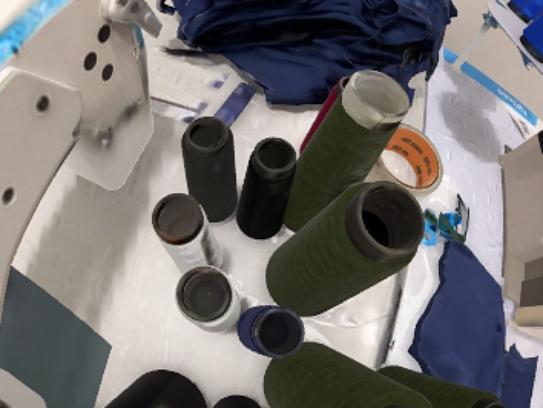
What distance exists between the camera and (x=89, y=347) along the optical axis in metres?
0.227

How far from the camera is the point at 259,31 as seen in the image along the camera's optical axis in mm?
333

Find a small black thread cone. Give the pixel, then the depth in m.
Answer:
(267, 209), 0.229 m

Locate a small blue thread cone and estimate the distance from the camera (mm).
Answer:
(263, 338), 177 mm

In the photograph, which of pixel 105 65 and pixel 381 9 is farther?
pixel 381 9

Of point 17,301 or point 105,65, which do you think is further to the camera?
point 17,301

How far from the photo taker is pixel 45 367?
0.210 m

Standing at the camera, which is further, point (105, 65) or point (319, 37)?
point (319, 37)

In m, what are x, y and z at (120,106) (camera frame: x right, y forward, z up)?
(-0.123, 0.216, 0.081)

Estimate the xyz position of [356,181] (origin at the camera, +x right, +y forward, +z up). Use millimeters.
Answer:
(60, 207, 16)

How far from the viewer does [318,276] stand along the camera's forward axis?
16.0 cm

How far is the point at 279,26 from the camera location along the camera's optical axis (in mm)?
325

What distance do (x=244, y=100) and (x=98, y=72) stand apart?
0.198 metres

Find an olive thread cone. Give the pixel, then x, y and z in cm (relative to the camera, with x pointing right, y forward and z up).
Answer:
(356, 261), at (3.7, 12.4, -2.5)

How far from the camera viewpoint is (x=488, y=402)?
13.1cm

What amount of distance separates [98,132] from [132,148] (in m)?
0.063

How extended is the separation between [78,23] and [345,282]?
0.213 meters

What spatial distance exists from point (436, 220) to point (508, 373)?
26.4cm

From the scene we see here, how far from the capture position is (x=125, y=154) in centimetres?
25.2

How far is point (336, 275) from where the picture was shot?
14.4cm
